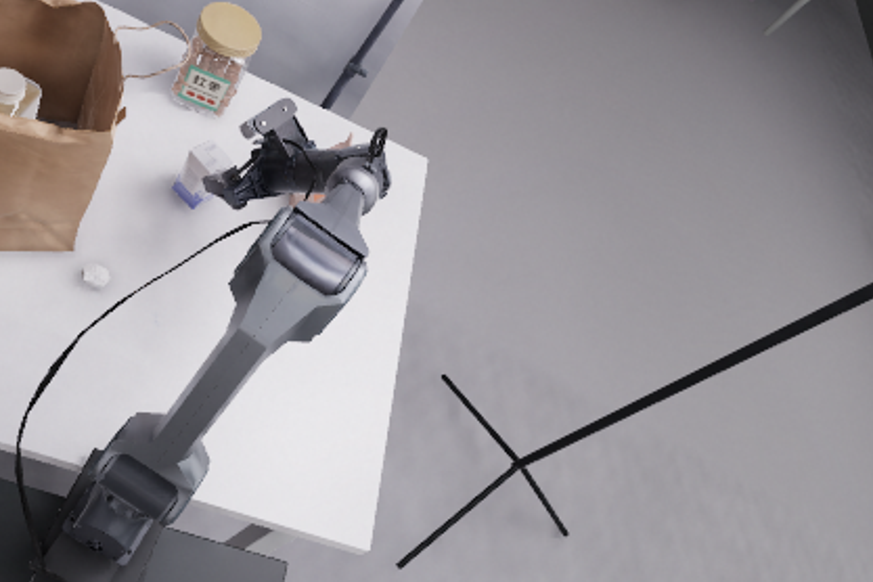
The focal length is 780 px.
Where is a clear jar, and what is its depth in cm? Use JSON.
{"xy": [218, 42], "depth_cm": 111.8}
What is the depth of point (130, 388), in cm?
95.8
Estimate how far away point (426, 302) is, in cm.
224.8
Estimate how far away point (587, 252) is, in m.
2.72
